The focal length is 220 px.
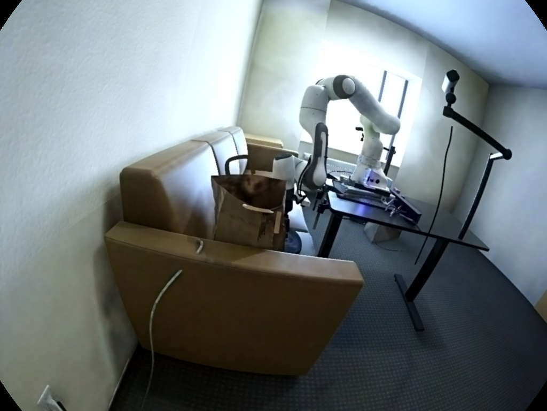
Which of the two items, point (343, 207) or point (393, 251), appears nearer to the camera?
point (343, 207)

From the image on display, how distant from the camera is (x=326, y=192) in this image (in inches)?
41.87

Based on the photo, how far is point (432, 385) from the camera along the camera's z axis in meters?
0.741

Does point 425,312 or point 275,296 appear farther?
point 425,312

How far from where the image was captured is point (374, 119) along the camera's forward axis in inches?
36.27

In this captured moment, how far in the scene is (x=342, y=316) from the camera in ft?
2.011

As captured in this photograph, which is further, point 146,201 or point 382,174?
point 382,174

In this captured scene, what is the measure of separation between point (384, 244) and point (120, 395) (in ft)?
8.455

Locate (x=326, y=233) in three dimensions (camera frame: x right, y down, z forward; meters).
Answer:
(0.312, 0.163, 1.295)

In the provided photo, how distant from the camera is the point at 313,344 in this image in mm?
678

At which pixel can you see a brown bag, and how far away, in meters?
(236, 217), 0.585 meters

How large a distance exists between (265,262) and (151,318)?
0.388m

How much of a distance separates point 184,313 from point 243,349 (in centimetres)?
26.0

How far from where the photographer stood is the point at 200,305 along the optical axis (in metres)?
0.589

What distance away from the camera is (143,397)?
0.568m

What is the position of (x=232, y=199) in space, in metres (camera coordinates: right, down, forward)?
(-0.105, -0.014, 0.567)

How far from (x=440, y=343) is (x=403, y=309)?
1.358 feet

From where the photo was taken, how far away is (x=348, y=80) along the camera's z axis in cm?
74.2
